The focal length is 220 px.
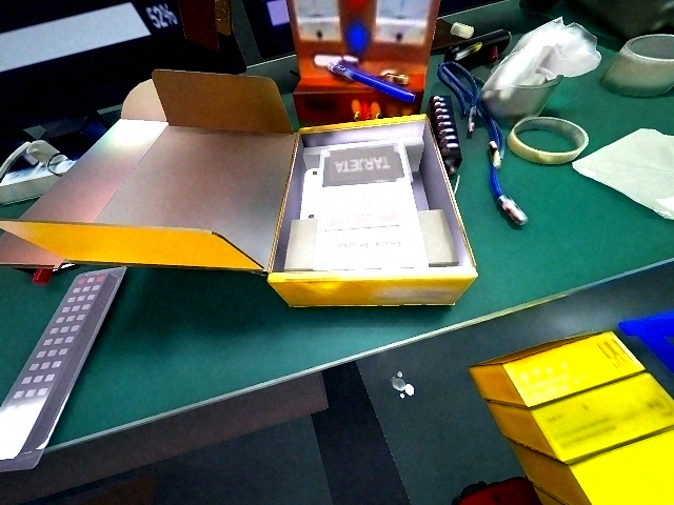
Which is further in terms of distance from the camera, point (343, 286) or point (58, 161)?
point (58, 161)

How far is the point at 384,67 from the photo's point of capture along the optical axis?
334 mm

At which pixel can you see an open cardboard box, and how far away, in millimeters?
[141,193], 214 millimeters

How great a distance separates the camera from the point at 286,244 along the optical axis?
0.715ft

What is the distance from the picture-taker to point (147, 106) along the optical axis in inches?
10.87

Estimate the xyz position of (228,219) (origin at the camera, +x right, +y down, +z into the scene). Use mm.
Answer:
(-103, -31, 203)

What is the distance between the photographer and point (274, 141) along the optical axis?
26.9 centimetres

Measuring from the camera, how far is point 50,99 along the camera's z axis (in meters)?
0.35

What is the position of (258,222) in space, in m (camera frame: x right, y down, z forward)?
(-0.074, -0.028, 0.203)

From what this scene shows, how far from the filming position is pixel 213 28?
16.7 cm

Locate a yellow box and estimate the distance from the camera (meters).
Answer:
(627, 412), 0.349 meters

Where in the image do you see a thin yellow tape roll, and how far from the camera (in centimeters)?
[517,146], 29.7 centimeters

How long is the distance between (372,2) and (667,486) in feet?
2.59

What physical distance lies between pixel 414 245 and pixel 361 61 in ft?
1.06

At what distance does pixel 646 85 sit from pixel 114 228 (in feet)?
2.19

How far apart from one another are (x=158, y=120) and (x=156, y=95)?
0.03 m

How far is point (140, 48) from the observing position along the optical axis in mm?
334

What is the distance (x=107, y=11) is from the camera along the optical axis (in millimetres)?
297

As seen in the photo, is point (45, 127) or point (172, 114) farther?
point (45, 127)

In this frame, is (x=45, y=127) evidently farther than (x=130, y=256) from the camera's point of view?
Yes

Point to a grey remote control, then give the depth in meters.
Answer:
(18, 435), 0.182 meters

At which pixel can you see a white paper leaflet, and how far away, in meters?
(390, 250), 0.195 meters
